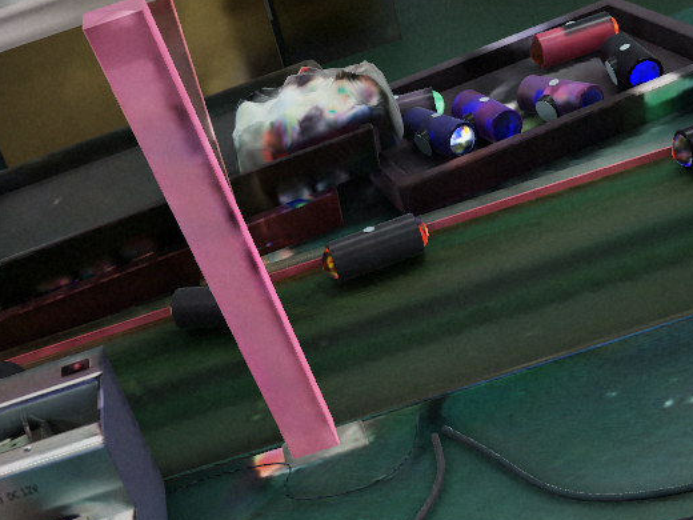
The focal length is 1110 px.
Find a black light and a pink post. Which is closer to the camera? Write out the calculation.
Black light: pixel (356, 262), depth ~ 115.5 cm
Pink post: pixel (181, 144), depth ~ 77.2 cm
Comparison: 77.2 < 115.5
Closer: pink post
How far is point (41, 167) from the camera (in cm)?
146.3
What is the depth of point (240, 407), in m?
1.047
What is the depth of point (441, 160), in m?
1.318
